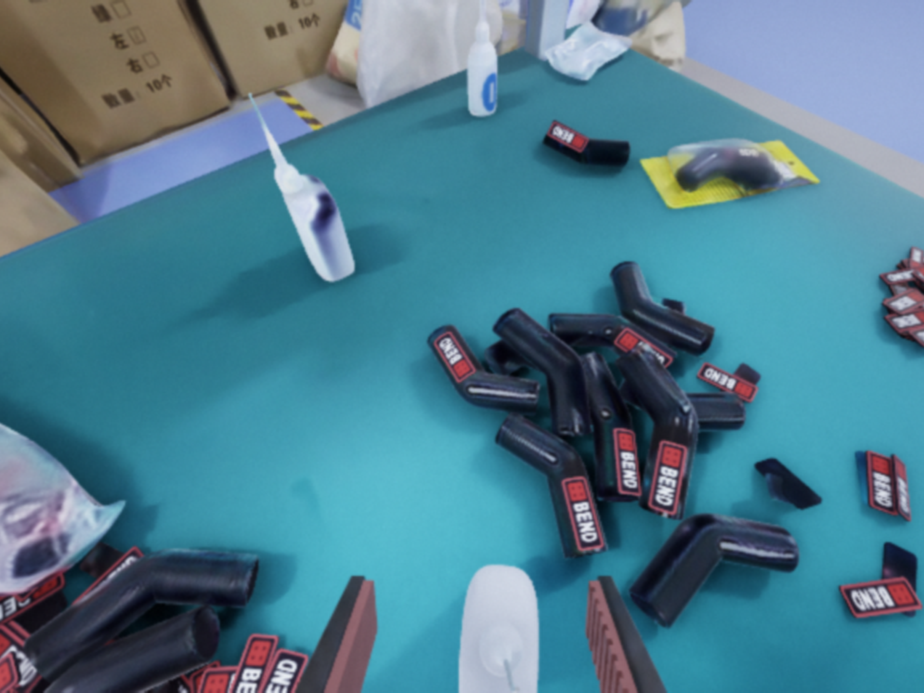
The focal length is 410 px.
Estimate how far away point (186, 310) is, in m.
0.303
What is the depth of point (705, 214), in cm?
35.6
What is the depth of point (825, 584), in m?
0.215
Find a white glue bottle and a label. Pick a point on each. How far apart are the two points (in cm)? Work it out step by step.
White glue bottle: at (493, 640), depth ≈ 13.6 cm
Label: at (748, 392), depth ≈ 26.4 cm
Gap across the image ≈ 18.0 cm
Depth gap = 26.4 - 13.6 = 12.8 cm
Total distance = √(gap across the image² + depth gap²) = √(18.0² + 12.8²) = 22.1 cm
